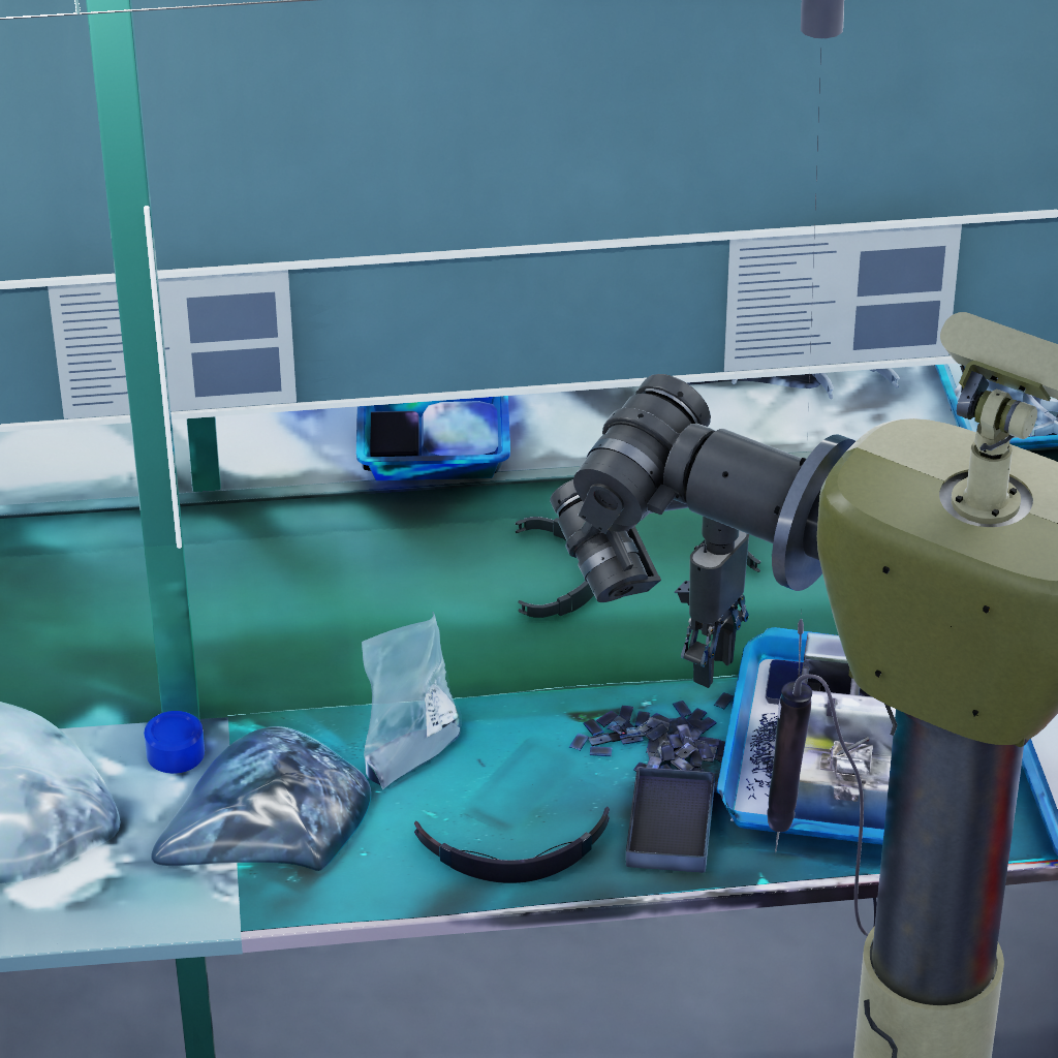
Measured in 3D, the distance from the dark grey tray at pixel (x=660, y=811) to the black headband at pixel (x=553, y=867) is 0.16 m.
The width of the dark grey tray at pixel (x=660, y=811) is 0.10 m.
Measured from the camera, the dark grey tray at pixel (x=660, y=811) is 3.94 m away.
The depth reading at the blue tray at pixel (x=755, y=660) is 4.15 m.
